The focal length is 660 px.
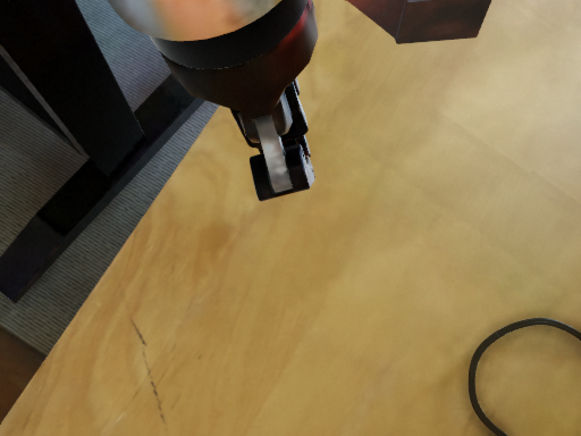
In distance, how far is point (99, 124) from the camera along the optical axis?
0.99 metres

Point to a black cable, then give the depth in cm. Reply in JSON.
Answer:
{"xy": [506, 328], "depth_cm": 42.7}

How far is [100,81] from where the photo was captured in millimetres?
913

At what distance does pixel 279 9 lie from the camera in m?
0.26

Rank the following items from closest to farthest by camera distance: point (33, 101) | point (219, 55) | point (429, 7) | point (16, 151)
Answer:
point (429, 7) < point (219, 55) < point (33, 101) < point (16, 151)

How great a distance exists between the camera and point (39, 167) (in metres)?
1.29

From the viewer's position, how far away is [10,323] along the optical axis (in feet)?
3.98

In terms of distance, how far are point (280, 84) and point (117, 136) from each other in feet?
2.68

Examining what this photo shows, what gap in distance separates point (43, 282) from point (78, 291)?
0.229 ft

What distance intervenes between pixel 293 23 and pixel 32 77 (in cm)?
60.0

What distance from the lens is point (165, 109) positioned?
118.3cm

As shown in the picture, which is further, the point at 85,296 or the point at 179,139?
the point at 179,139

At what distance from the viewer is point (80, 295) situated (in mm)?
1225

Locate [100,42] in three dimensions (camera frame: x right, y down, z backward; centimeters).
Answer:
(-39.7, -36.6, -137.0)

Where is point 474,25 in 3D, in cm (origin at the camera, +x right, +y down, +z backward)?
(7.0, -7.3, -25.0)

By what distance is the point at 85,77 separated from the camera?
34.51 inches

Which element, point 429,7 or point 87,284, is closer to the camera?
point 429,7

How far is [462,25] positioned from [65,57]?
0.67 metres
